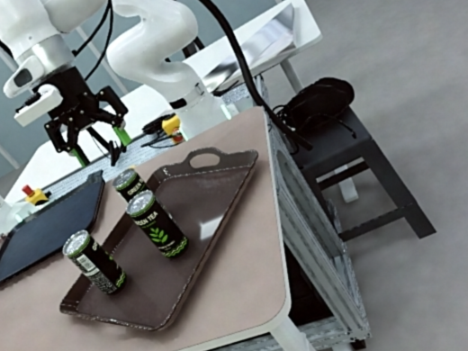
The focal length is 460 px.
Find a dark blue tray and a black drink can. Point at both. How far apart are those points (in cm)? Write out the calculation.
Dark blue tray: at (67, 212), depth ≈ 118.8 cm
Black drink can: at (148, 216), depth ≈ 72.7 cm
Gap across the image ≈ 23.1 cm
Depth gap = 118.8 − 72.7 = 46.1 cm
Total distance = √(gap across the image² + depth gap²) = √(23.1² + 46.1²) = 51.6 cm
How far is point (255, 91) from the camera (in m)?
1.364
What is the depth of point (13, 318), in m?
0.961
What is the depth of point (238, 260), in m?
0.691
